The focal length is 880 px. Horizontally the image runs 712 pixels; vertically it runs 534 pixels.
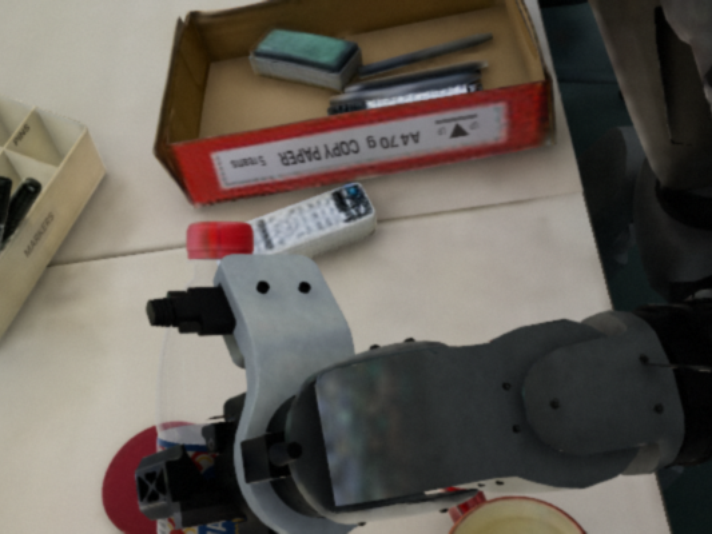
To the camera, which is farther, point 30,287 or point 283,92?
point 283,92

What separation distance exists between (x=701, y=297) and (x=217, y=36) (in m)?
0.69

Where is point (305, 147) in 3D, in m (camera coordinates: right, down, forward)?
(-0.044, -0.103, 0.758)

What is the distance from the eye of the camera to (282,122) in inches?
33.60

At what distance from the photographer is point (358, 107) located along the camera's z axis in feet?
2.69

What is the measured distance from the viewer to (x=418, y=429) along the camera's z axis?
269 mm

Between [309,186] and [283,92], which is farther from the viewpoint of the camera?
[283,92]

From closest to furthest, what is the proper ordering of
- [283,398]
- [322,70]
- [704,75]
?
[283,398] → [704,75] → [322,70]

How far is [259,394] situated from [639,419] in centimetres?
14.0

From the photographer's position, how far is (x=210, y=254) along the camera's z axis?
413 millimetres

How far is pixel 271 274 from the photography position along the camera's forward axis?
379mm

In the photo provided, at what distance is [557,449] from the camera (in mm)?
285

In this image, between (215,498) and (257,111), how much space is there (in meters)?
0.57

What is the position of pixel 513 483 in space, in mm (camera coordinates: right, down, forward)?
(52, 72, 292)

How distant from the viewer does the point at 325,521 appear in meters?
0.34

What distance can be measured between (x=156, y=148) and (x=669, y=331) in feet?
1.76

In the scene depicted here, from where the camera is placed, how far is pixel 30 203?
0.72 metres

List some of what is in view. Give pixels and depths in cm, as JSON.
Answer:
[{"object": "green whiteboard eraser", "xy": [309, 56], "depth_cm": 86.1}, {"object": "long dark grey pencil", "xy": [386, 66], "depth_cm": 86.9}]
